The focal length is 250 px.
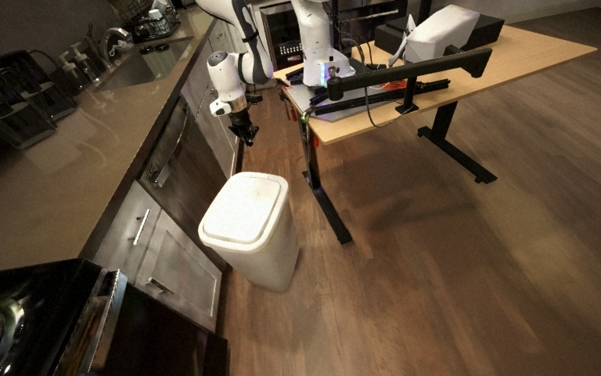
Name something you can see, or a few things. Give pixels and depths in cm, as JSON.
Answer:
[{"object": "dish rack", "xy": [155, 26], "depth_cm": 174.9}, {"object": "cabinet door", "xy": [223, 149], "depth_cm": 174.2}, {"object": "white trash bin", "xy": [249, 232], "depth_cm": 93.6}, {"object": "drawer", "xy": [138, 204], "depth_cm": 80.0}]

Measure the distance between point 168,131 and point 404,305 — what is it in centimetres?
137.1

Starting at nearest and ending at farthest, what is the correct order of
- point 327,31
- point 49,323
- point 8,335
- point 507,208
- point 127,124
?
point 49,323, point 8,335, point 327,31, point 127,124, point 507,208

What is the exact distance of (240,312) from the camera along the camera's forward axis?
1.314 meters

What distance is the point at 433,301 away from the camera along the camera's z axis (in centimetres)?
121.4

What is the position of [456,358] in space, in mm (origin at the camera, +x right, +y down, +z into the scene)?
(671, 731, 1055)

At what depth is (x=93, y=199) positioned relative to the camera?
2.270 ft

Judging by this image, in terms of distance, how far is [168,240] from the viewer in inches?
37.02

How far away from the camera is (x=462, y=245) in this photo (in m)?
1.379

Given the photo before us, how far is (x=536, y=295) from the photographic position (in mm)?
1166

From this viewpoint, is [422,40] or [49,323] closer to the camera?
[49,323]

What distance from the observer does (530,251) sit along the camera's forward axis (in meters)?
1.305

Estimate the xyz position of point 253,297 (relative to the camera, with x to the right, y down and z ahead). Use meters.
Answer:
(-0.262, 0.603, 1.357)

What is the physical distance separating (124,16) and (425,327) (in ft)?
8.683

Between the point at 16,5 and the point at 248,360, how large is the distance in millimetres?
1955

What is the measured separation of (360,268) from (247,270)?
2.074ft

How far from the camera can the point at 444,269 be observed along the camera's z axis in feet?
4.294

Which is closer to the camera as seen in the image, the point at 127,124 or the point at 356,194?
the point at 127,124
